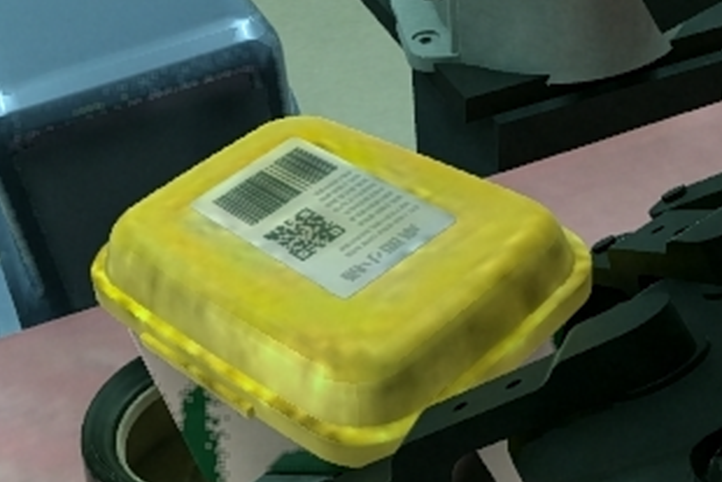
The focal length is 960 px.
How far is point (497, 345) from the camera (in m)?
0.169
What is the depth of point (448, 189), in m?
0.188
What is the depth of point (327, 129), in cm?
21.1
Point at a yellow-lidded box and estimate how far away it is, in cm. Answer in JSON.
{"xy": [269, 241], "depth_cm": 18.4}
